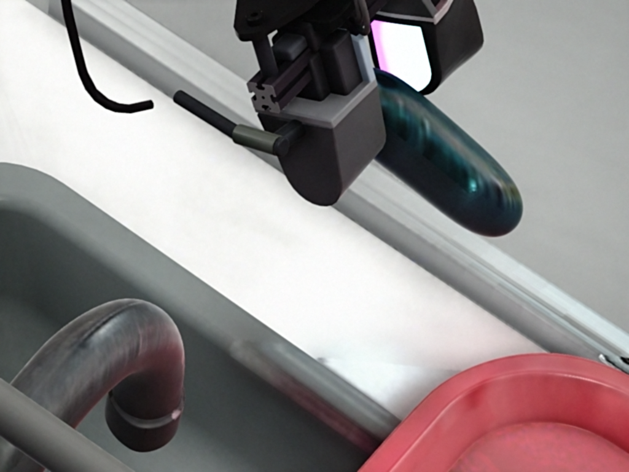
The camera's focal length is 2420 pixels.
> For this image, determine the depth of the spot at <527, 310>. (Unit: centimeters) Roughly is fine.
Roughly 83 centimeters
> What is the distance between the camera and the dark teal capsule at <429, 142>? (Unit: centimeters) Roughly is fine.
Roughly 75 centimeters
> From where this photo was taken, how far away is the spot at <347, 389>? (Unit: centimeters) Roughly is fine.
Roughly 80 centimeters
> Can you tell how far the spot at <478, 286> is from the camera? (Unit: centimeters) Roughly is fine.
Roughly 84 centimeters
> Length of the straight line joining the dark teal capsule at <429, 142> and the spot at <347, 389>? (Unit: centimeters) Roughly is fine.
Roughly 10 centimeters
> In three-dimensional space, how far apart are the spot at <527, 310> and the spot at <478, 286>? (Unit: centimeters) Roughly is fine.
Roughly 2 centimeters
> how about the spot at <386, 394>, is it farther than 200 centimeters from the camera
Nope
